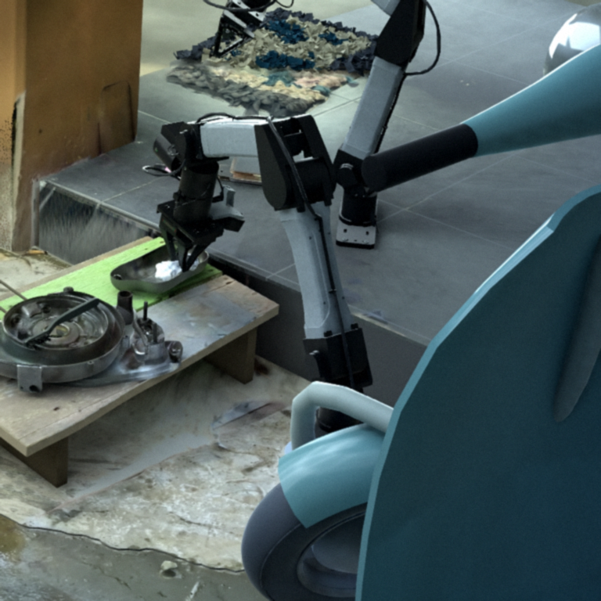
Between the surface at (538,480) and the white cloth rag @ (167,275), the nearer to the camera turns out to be the surface at (538,480).
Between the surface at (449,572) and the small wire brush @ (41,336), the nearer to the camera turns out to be the surface at (449,572).
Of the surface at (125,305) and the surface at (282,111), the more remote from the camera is the surface at (282,111).
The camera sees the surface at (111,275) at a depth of 2.96m.
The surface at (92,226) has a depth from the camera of 3.25m.
